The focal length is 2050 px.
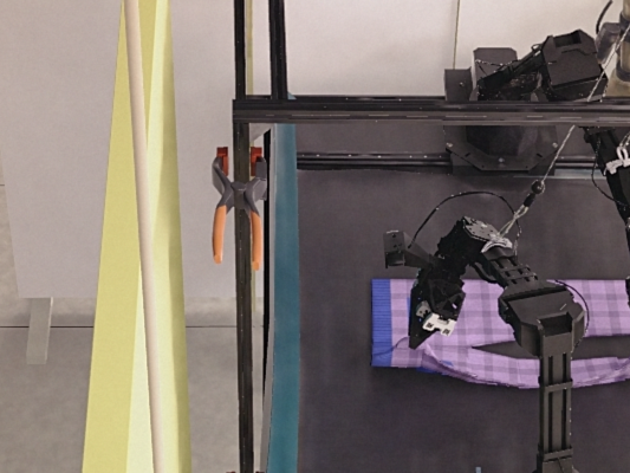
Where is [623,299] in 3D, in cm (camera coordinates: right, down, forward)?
(52.4, 10.7, 348.3)

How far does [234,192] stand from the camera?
2.26 metres

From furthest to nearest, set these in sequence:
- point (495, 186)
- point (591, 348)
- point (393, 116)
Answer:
point (495, 186), point (591, 348), point (393, 116)

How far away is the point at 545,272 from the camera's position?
3.54 meters

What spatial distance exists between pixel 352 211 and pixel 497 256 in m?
0.66

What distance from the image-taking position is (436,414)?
129.95 inches

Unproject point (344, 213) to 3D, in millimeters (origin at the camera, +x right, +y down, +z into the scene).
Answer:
(52, -41, 3634)

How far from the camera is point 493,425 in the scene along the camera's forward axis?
328.6 cm

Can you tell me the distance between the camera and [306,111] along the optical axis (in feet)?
7.46

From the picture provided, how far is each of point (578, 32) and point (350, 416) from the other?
72.6 cm

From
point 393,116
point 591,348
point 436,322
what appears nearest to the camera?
point 393,116

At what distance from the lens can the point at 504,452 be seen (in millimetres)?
3246

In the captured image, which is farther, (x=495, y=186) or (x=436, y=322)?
(x=495, y=186)

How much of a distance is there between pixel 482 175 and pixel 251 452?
114.2 cm

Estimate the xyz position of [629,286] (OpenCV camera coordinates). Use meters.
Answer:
(0.493, 0.079, 3.216)

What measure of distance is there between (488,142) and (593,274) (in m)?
0.32

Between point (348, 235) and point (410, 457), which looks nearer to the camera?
point (410, 457)

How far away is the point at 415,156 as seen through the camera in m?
3.72

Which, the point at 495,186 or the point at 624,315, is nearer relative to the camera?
the point at 624,315

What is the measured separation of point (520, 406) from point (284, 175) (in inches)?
24.38

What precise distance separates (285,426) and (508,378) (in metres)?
0.39

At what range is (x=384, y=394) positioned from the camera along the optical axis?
333.0 cm

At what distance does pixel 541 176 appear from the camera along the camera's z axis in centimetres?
371.1
